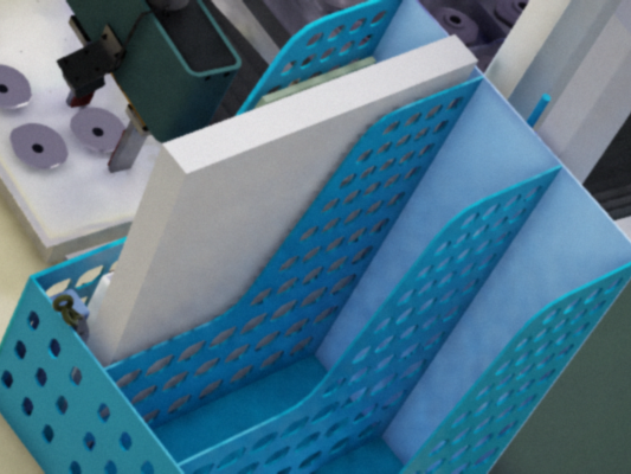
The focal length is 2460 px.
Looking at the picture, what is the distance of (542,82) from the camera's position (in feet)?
5.30

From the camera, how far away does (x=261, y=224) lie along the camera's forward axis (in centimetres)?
154.0

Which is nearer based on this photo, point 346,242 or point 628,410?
point 346,242

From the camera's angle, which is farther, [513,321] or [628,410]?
[628,410]

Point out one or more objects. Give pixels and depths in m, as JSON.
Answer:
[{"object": "blue file basket", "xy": [393, 391], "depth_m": 1.692}]

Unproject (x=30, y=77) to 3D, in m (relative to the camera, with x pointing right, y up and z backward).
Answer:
(-0.211, 0.118, -1.822)

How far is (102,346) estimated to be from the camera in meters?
1.56

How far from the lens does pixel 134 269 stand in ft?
4.90

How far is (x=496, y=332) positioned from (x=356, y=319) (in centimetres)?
13.6

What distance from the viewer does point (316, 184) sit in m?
1.55

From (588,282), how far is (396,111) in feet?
0.53

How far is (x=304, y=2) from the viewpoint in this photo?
175.9cm

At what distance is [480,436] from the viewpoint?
1.60 metres

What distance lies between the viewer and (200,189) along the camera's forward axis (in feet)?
4.71

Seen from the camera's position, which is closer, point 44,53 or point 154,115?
point 154,115

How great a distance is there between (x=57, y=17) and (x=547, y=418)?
1.574 ft

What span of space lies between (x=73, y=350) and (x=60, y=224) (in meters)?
0.20

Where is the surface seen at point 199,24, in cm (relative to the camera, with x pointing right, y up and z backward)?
(-8.0, 14.6, -169.0)
